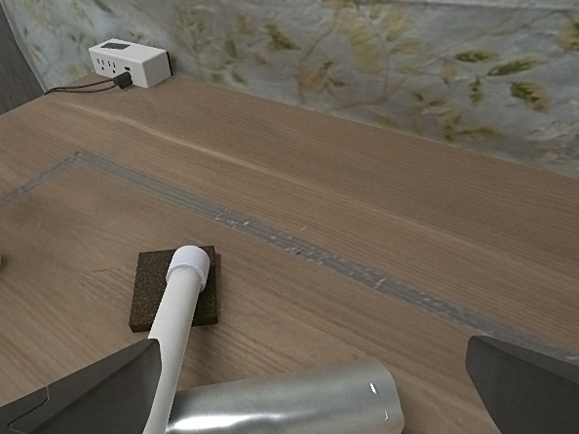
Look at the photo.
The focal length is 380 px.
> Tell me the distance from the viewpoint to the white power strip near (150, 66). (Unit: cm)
That's 65.9 cm.
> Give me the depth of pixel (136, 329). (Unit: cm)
Approximately 30.2 cm.
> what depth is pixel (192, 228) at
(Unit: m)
It's roughly 0.407 m from the lens.
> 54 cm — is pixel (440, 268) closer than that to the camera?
yes
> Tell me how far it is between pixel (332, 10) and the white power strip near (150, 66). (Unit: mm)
They're about 344 mm apart.
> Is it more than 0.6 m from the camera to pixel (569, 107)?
no
